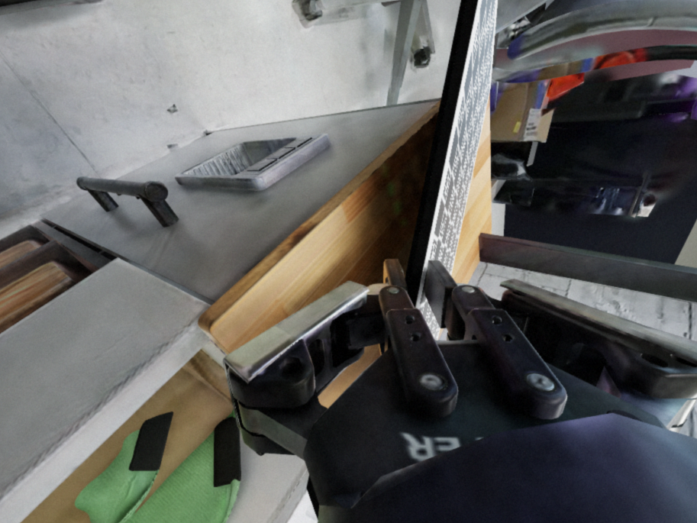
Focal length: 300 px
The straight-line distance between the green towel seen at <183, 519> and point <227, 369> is 231 mm.
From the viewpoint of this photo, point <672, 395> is 73 mm away.
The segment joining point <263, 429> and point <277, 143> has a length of 352 mm.
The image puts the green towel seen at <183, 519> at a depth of 224 mm.
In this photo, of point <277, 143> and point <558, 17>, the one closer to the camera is point <277, 143>.
